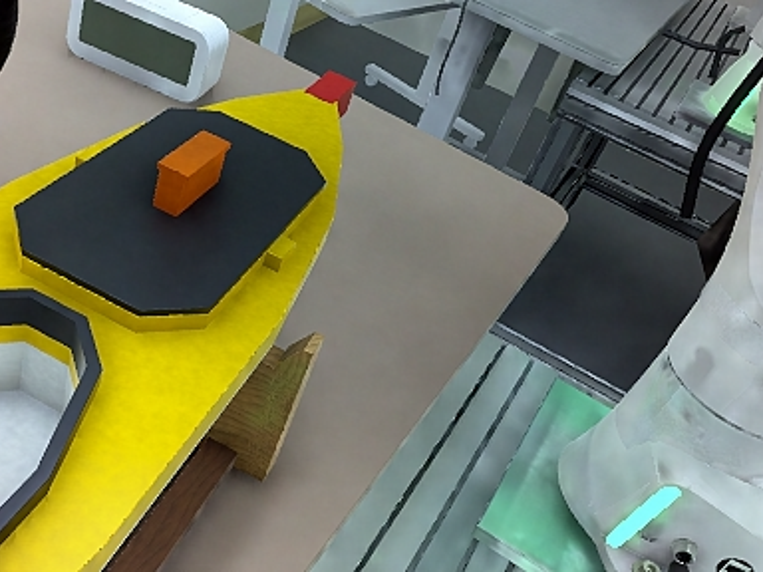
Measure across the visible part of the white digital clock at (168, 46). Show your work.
Actual size: about 14.2 cm
Edge pixels: (71, 4), (222, 69)
Apparent size = sqrt((222 - 71)^2 + (69 - 4)^2) = 164 px
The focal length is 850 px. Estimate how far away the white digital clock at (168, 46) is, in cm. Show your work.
Distance = focal length * actual size / apparent size = 850 * 14.2 / 164 = 73.6 cm
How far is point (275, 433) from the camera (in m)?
0.430
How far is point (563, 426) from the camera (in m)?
0.751
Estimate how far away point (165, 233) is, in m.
0.355
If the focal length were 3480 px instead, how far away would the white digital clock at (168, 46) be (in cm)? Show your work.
Distance = focal length * actual size / apparent size = 3480 * 14.2 / 164 = 301.3 cm
